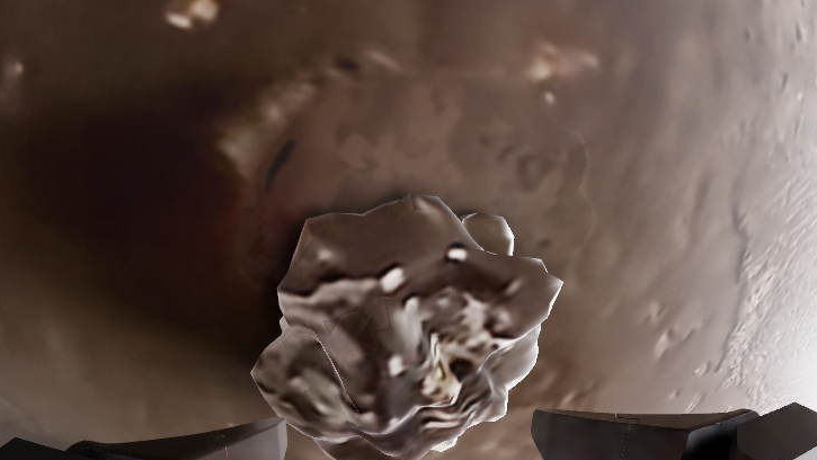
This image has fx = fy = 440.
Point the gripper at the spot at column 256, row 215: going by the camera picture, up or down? Up from the camera's view.
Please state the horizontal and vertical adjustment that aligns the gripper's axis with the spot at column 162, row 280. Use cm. Adjust 9.2 cm to the left and 4.7 cm up.
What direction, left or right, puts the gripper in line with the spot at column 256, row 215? From what I can see, left.
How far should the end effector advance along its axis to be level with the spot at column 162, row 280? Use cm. Roughly 1.8 cm.
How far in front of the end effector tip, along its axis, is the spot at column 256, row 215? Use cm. 0.8 cm forward.
